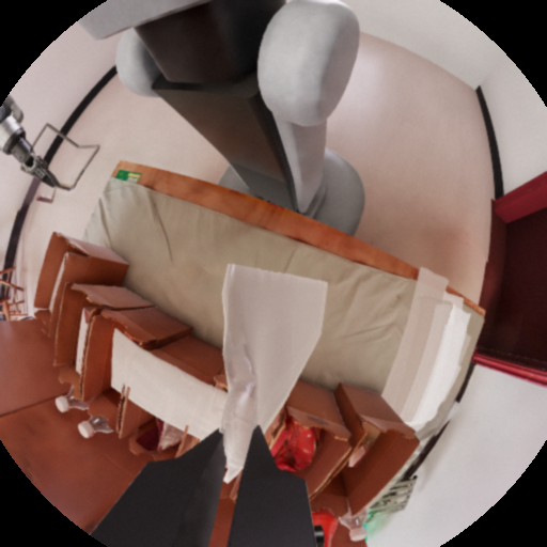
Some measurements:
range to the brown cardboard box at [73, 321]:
33.1 centimeters.
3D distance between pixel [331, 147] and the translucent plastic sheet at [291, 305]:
114.0 centimeters.
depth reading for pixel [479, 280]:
86.5 centimeters.
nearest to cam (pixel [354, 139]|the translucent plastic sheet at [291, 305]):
The translucent plastic sheet at [291, 305].
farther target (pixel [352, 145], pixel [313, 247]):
Pixel [352, 145].
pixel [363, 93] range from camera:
104.1 centimeters.
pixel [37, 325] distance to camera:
32.9 centimeters.
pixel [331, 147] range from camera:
101.1 centimeters.
